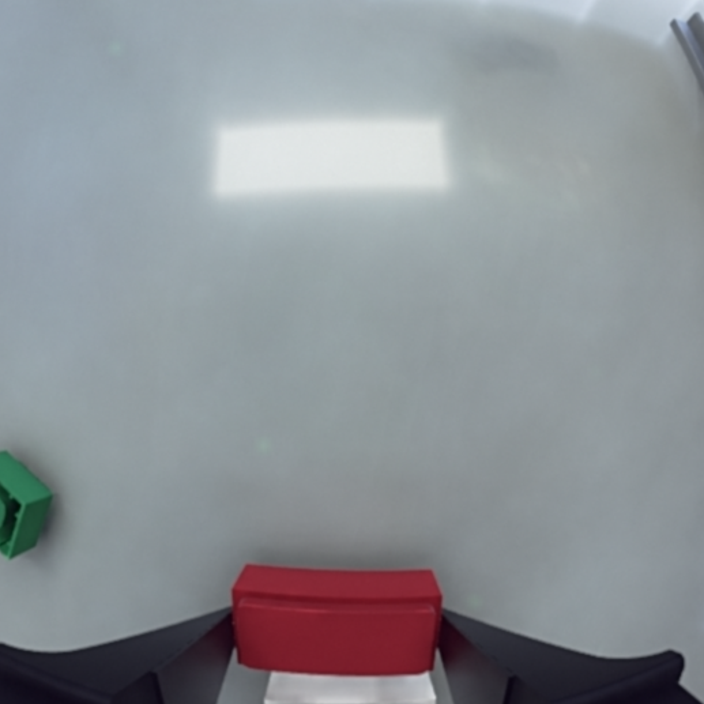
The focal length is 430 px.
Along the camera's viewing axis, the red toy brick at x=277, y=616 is 4.2 inches out.
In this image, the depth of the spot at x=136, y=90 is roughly 6.1 inches.
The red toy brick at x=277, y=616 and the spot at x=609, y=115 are 9.7 inches apart.
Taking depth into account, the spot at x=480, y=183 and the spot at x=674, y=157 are 4.7 inches apart.
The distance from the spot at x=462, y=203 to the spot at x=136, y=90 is 6.2 inches.
